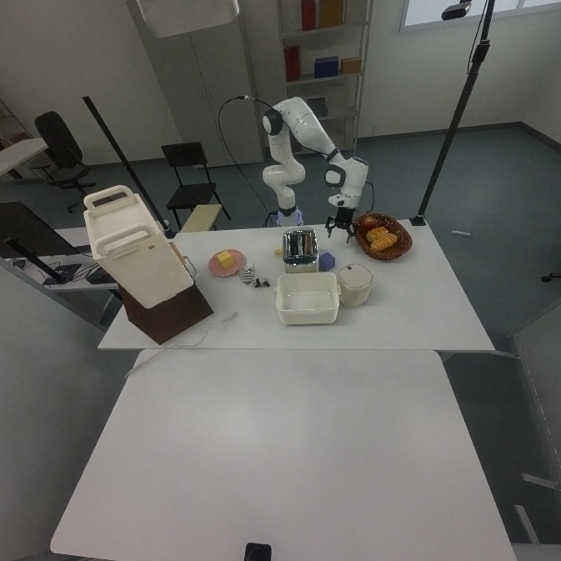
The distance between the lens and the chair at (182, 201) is 2.383 meters.
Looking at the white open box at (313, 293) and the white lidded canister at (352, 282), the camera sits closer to the white lidded canister.
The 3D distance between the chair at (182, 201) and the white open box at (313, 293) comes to 1.945 meters.
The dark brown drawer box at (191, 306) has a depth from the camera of 0.957 meters.
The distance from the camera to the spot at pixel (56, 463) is 0.896 meters.
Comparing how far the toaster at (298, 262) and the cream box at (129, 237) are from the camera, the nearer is the cream box.
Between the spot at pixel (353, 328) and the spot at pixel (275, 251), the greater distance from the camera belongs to the spot at pixel (275, 251).
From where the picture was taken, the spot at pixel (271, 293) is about 1.090 meters away.
